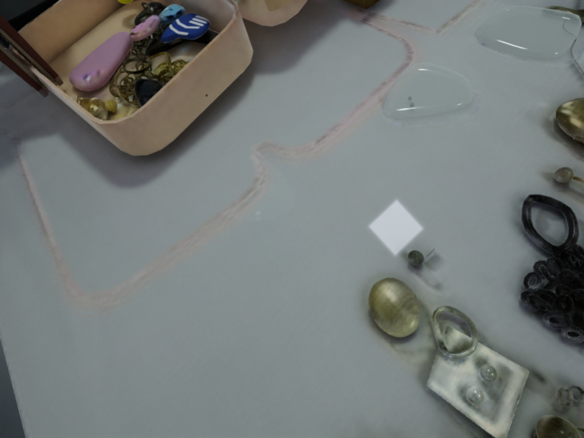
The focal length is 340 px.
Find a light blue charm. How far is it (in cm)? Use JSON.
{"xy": [168, 16], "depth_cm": 23.6}
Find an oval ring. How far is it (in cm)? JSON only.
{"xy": [461, 316], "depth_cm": 12.5}
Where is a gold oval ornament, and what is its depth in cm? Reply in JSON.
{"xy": [398, 302], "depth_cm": 13.0}
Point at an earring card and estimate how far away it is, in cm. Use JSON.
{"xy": [491, 397], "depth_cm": 11.0}
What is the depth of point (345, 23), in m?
0.237
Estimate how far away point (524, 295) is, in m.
0.126
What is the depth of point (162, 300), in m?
0.156
